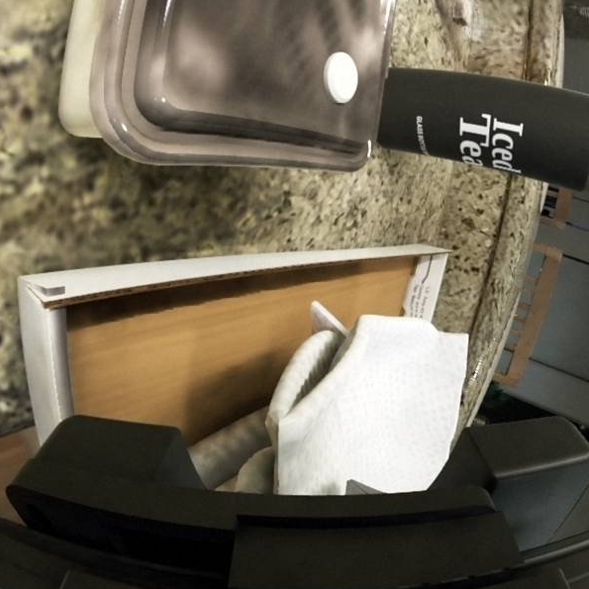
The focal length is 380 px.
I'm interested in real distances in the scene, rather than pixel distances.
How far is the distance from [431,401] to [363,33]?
20.4 cm

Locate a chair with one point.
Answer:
[542, 302]

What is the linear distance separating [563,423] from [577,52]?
1.18 meters

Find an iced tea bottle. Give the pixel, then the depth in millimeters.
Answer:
(539, 123), 181 millimeters

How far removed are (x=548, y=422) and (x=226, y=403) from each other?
0.21m

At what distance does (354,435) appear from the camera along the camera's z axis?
19.2 centimetres

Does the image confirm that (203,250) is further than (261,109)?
Yes

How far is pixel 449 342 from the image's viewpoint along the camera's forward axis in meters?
0.20

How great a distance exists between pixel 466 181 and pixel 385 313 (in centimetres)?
21.7

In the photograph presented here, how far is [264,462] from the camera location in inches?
4.50

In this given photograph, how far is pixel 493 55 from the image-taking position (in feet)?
1.24

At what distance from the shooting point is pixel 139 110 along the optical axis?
70 mm

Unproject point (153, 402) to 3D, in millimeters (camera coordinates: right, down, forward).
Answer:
(-73, 56, 180)

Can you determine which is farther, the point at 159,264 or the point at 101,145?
the point at 159,264

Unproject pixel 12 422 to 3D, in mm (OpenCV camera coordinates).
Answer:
(-120, 54, 122)

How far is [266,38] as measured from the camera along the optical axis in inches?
3.31

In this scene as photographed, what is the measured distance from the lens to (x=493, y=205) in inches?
16.87

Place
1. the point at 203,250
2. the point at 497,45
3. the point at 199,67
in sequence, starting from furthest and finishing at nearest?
the point at 497,45 → the point at 203,250 → the point at 199,67

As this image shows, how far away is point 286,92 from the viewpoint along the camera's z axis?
0.10 meters
